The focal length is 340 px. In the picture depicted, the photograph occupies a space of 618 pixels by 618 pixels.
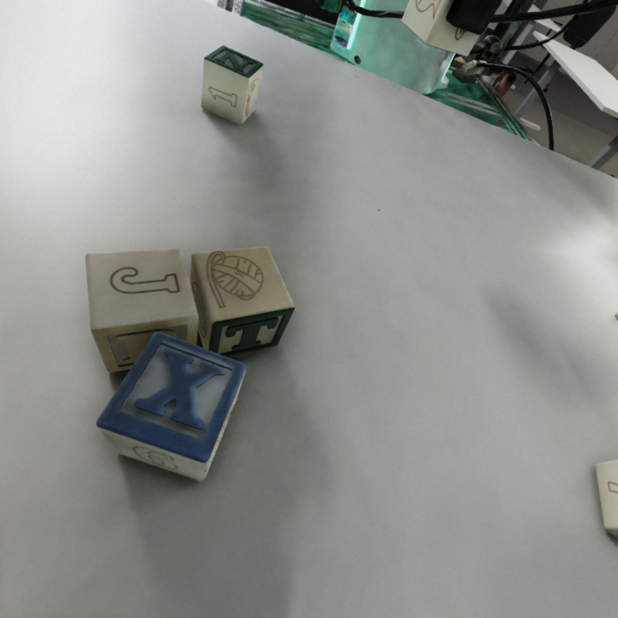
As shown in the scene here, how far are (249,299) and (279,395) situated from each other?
1.65 inches

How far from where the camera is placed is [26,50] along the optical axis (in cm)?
21.1

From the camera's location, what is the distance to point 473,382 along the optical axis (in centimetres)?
16.9

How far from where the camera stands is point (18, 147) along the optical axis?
0.544 feet

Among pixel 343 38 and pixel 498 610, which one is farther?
pixel 343 38

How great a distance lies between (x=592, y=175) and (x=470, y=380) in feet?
1.304

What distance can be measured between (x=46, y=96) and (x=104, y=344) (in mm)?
180

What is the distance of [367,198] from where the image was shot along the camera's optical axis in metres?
0.232

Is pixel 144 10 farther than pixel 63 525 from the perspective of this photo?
Yes

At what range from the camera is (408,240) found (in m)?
0.219

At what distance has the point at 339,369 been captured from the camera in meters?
0.150

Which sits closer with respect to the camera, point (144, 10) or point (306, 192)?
point (306, 192)

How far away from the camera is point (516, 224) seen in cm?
27.6

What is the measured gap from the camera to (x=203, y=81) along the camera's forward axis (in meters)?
0.219

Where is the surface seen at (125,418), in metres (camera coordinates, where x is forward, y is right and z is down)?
(0.086, -0.046, 0.028)

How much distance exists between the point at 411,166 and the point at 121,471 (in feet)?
0.909

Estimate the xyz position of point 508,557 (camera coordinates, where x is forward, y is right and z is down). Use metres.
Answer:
(0.126, 0.074, 0.092)

